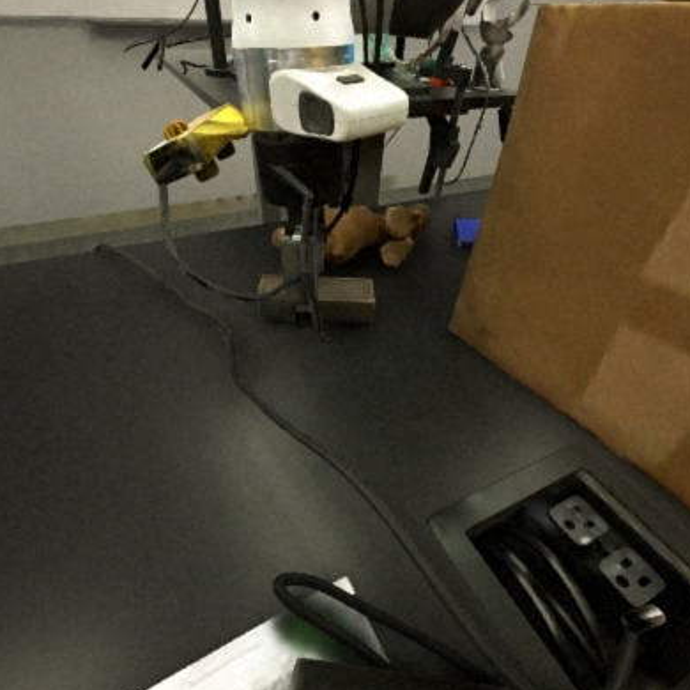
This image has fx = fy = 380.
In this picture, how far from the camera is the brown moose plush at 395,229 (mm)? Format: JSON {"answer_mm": 505}
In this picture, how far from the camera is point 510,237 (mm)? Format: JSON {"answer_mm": 332}
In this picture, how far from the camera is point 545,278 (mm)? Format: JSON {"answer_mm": 315}
